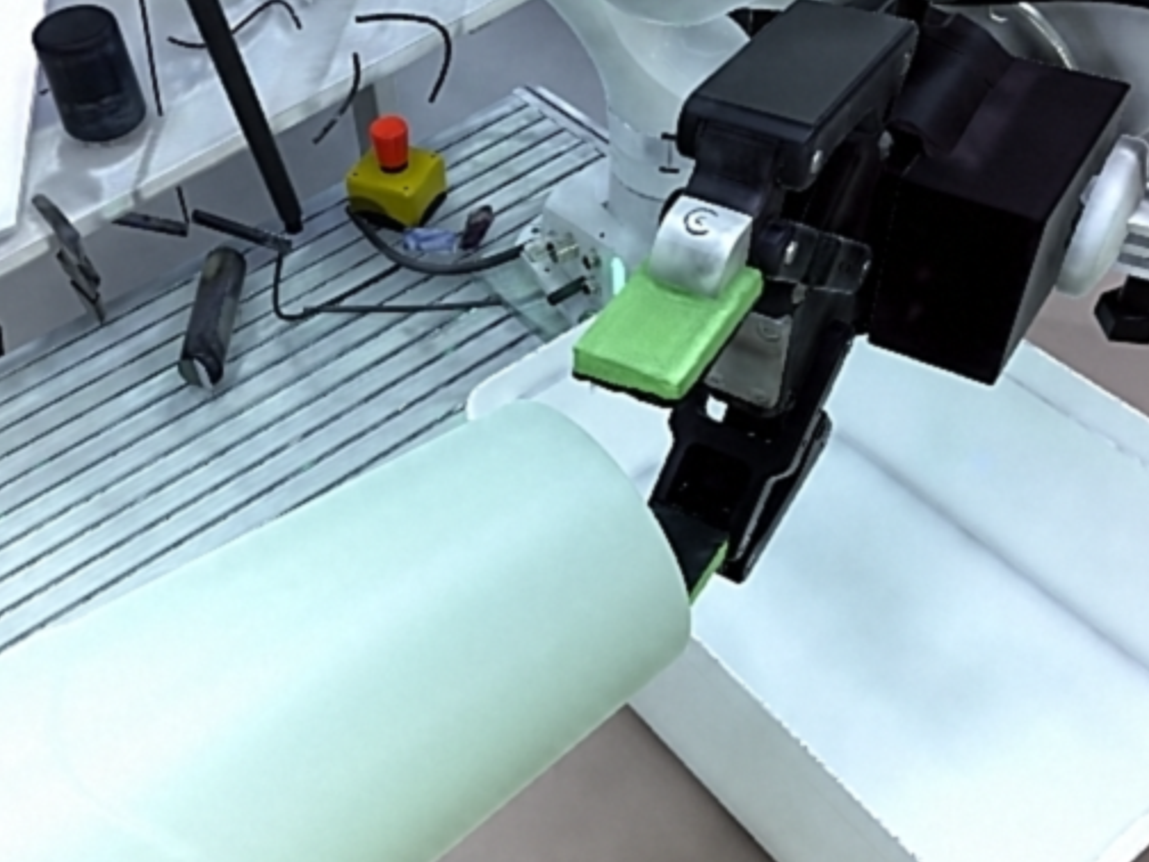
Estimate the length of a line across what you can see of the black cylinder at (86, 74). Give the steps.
Actual size ≈ 7.8 cm
Edge pixels: (48, 88), (129, 59)
Size in the image = √((129 − 48)² + (88 − 59)²) = 86 px
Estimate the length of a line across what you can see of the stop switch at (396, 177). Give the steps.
Actual size ≈ 9.0 cm
Edge pixels: (361, 159), (444, 201)
Size in the image = √((444 − 361)² + (201 − 159)²) = 93 px
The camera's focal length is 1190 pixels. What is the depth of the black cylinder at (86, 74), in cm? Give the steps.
Distance = focal length × actual size / size in the image = 1190 × 7.8 / 86 = 107.9 cm
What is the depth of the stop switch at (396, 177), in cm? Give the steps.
Distance = focal length × actual size / size in the image = 1190 × 9.0 / 93 = 115.2 cm
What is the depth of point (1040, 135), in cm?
28.8
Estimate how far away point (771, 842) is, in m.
0.578
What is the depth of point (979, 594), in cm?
67.4
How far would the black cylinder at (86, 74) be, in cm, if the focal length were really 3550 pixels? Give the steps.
Distance = focal length × actual size / size in the image = 3550 × 7.8 / 86 = 322.0 cm
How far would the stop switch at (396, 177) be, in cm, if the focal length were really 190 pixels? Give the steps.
Distance = focal length × actual size / size in the image = 190 × 9.0 / 93 = 18.4 cm
